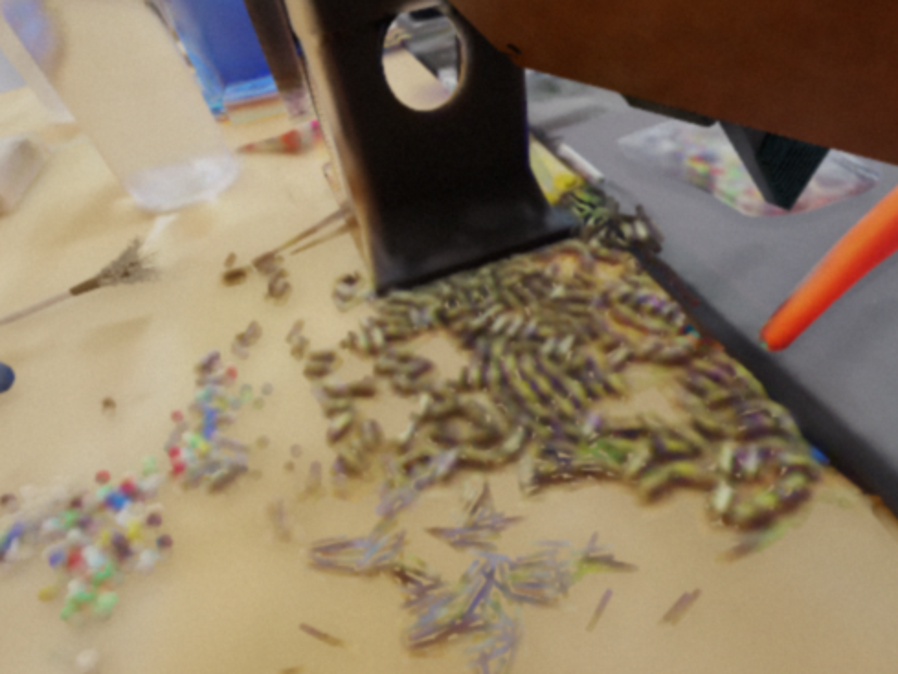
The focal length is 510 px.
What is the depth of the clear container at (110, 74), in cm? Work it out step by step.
Real size: about 6.3 cm
Opposite edges: (66, 106), (170, 33)
Size in pixels = sqrt((170 - 66)^2 + (106 - 33)^2) = 127 px
Depth = focal length * real size / size in pixels = 510 * 6.3 / 127 = 25.3 cm
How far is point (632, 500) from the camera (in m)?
0.13
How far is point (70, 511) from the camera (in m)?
0.15
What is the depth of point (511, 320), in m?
0.18
